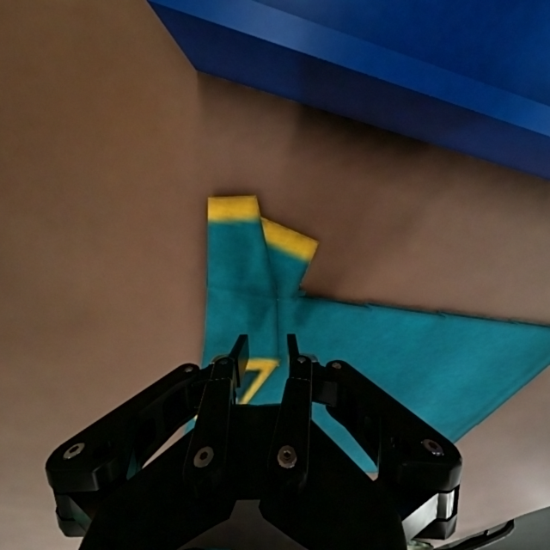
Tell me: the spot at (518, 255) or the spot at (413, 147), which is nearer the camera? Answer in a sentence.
From the camera's viewpoint, the closer of the spot at (518, 255) and the spot at (413, 147) is the spot at (413, 147).
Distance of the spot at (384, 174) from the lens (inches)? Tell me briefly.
The spot at (384, 174) sits 4.8 inches from the camera.
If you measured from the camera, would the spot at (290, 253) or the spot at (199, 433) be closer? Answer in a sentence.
Of the spot at (290, 253) and the spot at (199, 433), the camera is closer to the spot at (199, 433).
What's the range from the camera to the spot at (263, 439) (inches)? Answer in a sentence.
In this image, the depth of the spot at (263, 439) is roughly 2.7 inches.
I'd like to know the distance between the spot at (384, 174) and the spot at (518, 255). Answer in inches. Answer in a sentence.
The spot at (518, 255) lies at a distance from the spot at (384, 174) of about 5.1 inches.
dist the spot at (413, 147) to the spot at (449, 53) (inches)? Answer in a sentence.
The segment joining the spot at (413, 147) and the spot at (449, 53) has a length of 1.5 inches.
